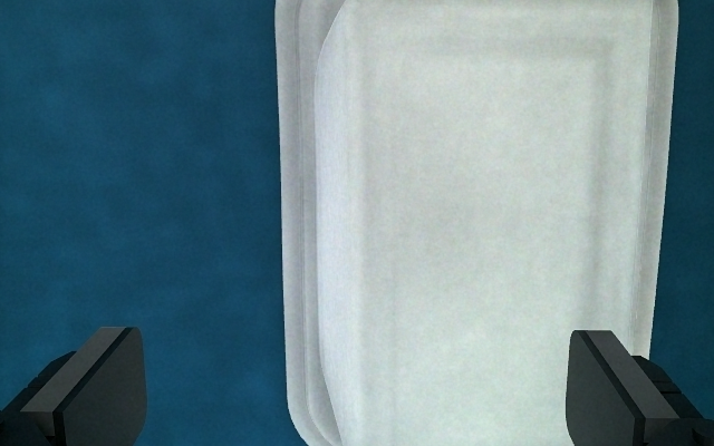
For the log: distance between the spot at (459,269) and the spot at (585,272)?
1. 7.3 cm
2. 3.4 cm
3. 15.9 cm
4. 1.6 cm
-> 2
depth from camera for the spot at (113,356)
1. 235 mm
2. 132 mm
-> 2
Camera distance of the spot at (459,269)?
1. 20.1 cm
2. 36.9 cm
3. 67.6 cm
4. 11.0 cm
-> 1
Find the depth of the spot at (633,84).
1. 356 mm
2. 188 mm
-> 2
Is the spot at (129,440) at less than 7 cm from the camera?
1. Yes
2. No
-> 2
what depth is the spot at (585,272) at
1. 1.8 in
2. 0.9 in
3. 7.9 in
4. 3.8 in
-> 3
